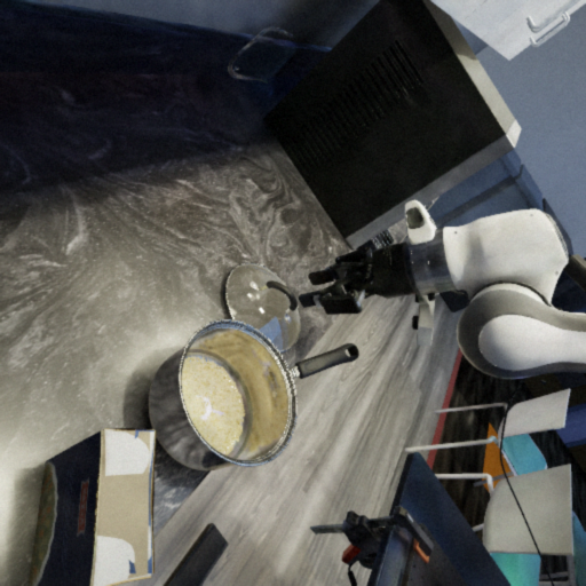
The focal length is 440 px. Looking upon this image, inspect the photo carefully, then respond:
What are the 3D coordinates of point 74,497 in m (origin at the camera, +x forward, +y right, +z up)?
(0.358, -0.178, -0.167)

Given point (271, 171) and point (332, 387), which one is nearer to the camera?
point (271, 171)

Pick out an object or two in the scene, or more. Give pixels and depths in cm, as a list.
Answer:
- blue pasta box (102, 475): 34.2 cm
- silver pan (267, 422): 58.6 cm
- cupboard door (490, 13): 64.1 cm

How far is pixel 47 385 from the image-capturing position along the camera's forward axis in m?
0.464

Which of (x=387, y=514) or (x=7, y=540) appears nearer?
(x=7, y=540)

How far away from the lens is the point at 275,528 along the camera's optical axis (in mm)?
1619

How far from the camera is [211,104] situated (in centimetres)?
92.5

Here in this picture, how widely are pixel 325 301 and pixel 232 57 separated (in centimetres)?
65.5

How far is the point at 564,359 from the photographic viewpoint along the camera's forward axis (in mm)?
462

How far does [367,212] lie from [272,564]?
128.4 cm

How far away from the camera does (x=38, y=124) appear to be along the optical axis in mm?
599

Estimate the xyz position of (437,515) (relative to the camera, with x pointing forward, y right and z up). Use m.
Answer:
(0.882, 0.291, -0.448)

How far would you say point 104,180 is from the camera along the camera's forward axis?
0.638m

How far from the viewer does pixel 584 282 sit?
737 millimetres

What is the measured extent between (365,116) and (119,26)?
50.3 centimetres

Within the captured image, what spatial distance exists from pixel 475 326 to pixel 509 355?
0.045m

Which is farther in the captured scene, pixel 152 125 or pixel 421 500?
pixel 421 500

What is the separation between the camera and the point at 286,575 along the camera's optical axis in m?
1.567
